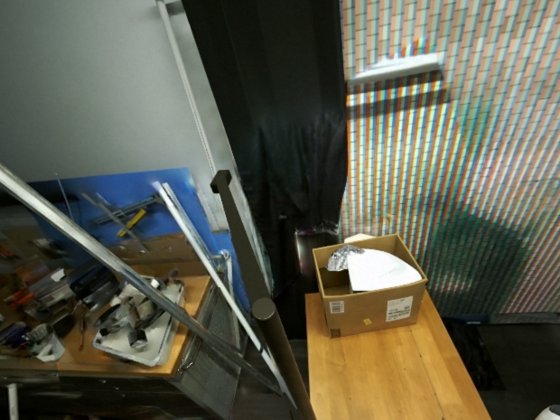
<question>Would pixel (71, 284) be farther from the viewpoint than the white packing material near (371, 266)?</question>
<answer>yes</answer>
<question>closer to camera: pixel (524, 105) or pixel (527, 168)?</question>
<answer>Pixel (524, 105).</answer>
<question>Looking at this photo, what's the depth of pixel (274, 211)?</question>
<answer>I'd estimate 1.200m.</answer>
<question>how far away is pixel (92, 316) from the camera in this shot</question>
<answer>It's 1.360m away.</answer>
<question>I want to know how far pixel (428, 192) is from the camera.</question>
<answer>About 1.164m from the camera.</answer>
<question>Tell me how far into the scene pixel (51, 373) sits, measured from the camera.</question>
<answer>It's about 1.198m away.</answer>
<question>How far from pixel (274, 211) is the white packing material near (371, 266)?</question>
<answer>About 0.510m.</answer>
